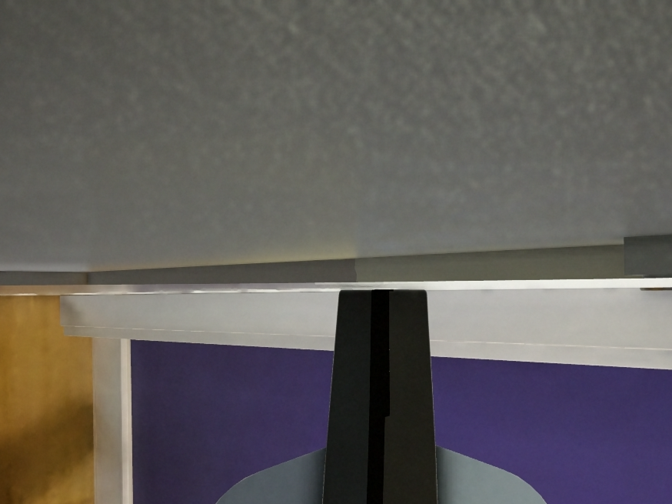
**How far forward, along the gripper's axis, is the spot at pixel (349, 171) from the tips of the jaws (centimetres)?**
11.4

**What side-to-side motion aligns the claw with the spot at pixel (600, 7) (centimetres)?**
2.7 right

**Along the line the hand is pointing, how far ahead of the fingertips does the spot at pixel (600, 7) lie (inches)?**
0.8

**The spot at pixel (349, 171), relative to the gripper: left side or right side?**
left

